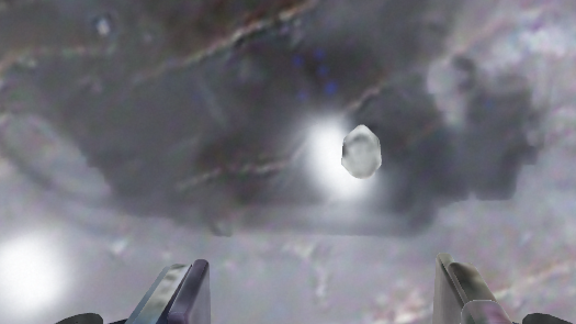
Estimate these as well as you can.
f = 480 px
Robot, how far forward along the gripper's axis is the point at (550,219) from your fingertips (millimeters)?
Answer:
38
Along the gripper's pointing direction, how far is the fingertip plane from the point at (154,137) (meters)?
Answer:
0.037
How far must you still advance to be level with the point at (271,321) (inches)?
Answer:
1.5
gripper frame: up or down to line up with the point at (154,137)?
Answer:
up
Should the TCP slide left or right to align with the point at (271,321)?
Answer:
left
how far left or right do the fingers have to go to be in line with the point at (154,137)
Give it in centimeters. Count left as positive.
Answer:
6.1
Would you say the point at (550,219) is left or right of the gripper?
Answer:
right
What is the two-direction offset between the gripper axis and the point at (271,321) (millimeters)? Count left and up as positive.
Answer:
[21, -37]
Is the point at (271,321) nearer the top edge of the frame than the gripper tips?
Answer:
no
